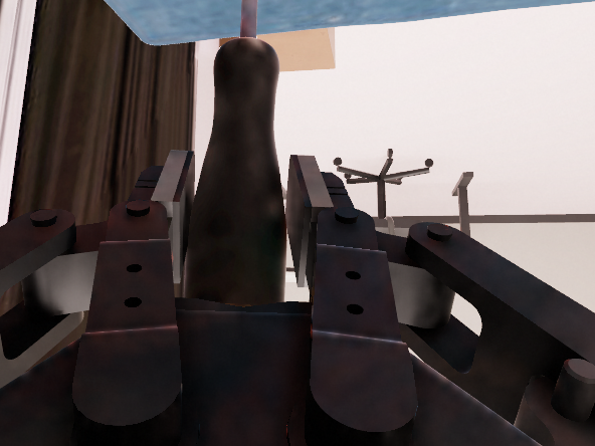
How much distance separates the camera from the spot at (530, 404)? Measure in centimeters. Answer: 8.6 cm
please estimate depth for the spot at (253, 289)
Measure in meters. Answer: 0.137 m
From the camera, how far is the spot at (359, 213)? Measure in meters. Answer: 0.121 m
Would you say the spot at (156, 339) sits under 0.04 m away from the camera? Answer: no
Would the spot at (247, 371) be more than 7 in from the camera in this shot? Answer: no
